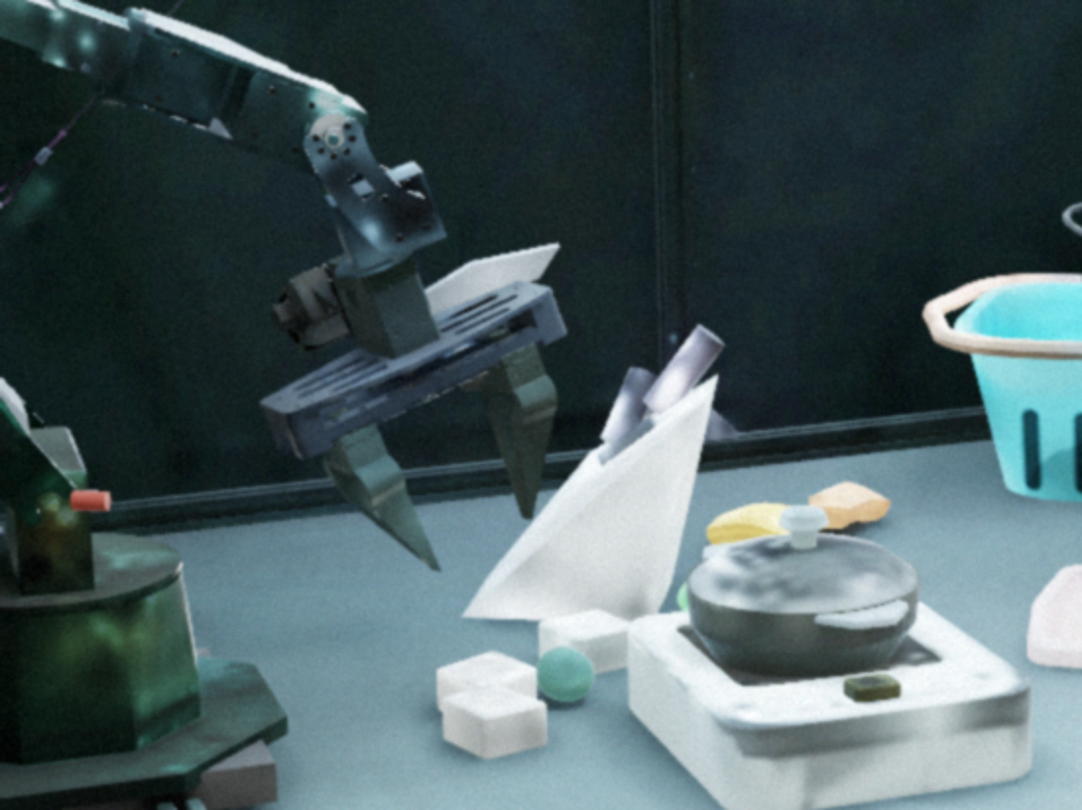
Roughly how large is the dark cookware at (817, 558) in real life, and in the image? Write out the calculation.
Actual size: about 9.6 cm
Opposite edges: (708, 558), (900, 558)
Apparent size = 900 - 708 = 192 px
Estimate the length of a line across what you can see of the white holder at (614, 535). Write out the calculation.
Actual size: about 7.9 cm
Opposite edges: (568, 478), (674, 566)
Apparent size = sqrt((674 - 568)^2 + (566 - 478)^2) = 138 px
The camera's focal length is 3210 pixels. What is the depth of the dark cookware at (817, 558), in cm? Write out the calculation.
Distance = focal length * actual size / apparent size = 3210 * 9.6 / 192 = 160.5 cm
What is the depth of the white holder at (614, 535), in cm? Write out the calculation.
Distance = focal length * actual size / apparent size = 3210 * 7.9 / 138 = 183.8 cm
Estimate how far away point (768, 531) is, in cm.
189.6
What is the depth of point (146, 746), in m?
1.508
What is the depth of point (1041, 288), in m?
2.147
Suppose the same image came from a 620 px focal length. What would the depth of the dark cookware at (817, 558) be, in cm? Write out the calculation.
Distance = focal length * actual size / apparent size = 620 * 9.6 / 192 = 31.0 cm
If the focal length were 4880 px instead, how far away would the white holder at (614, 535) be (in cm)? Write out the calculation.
Distance = focal length * actual size / apparent size = 4880 * 7.9 / 138 = 279.4 cm
